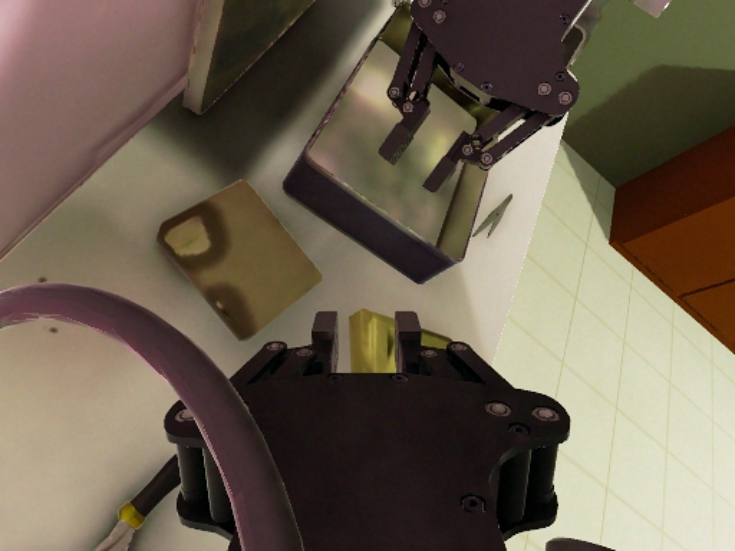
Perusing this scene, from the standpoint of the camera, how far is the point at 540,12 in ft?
0.704

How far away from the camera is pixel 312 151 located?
37.2 centimetres

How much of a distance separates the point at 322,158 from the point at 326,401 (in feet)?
0.957

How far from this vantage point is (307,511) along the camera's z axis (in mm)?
80

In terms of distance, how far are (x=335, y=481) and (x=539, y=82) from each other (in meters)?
0.200

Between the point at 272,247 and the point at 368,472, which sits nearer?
the point at 368,472

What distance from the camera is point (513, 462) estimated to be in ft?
0.330

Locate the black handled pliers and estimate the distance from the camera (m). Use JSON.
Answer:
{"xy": [137, 517], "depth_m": 0.228}

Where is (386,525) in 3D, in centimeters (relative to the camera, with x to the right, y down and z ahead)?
(0.3, 4.0, 7.7)

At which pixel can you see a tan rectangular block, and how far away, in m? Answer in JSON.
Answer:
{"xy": [216, 260], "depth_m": 0.281}

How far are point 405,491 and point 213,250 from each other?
227 millimetres

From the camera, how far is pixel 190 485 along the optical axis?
0.109 meters

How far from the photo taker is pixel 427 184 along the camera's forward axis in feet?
0.770

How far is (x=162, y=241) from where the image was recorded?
280 millimetres

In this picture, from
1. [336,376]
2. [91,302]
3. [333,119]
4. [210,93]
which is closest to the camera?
[91,302]

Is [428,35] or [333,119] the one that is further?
[333,119]

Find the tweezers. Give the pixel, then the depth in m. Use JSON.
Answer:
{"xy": [493, 217], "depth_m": 0.456}

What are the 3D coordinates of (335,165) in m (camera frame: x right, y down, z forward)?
(-0.026, -0.088, 0.379)

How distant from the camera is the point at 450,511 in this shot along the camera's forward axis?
0.080m
